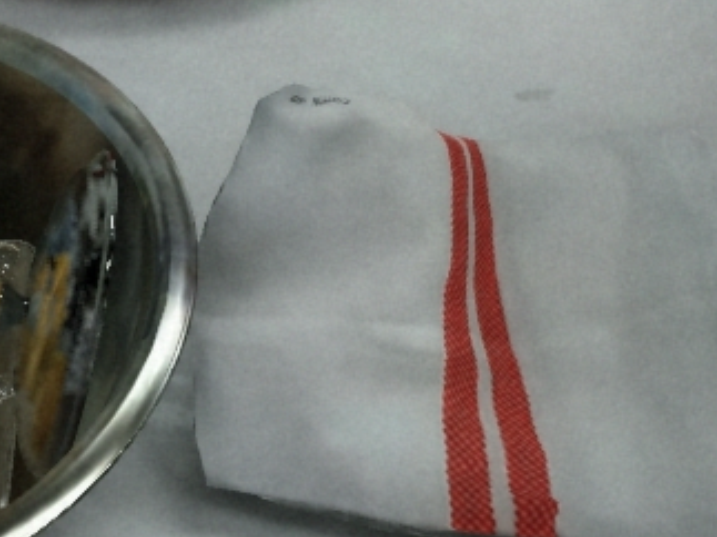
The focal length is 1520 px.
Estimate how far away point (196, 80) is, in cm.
52.5
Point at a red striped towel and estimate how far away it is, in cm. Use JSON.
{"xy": [531, 378], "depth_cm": 40.4}
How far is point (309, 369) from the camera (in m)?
0.39
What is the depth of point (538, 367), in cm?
40.6
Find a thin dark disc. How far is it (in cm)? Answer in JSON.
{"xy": [87, 220], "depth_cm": 35.4}
